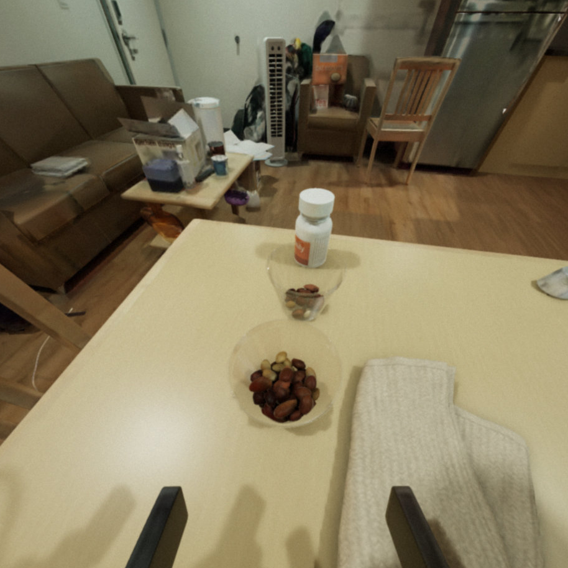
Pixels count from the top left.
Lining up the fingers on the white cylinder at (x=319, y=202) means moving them 2 inches right and 5 inches up.
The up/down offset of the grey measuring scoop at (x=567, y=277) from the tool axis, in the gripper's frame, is 2 inches up.
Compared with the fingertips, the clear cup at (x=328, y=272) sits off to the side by 2 inches right.
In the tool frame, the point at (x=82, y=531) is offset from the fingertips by 6 inches left, 4 inches down and 1 inch forward.
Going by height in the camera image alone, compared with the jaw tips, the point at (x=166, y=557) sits lower.
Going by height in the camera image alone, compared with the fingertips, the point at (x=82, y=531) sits lower.
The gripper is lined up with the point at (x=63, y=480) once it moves 7 inches left and 3 inches down.
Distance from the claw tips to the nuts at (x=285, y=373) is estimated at 4 inches.
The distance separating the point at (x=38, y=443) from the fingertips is 9 inches.
